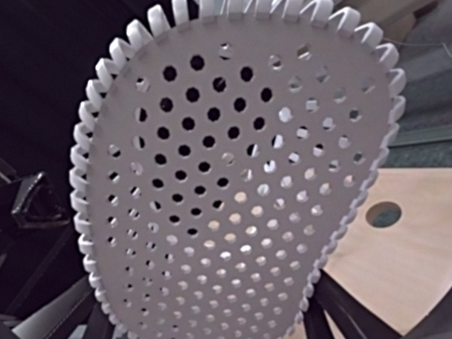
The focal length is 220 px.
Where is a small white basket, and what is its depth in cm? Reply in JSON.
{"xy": [250, 47], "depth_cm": 5.0}
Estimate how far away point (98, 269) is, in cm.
7.1
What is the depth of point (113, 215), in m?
0.064
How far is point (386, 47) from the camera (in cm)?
5.5
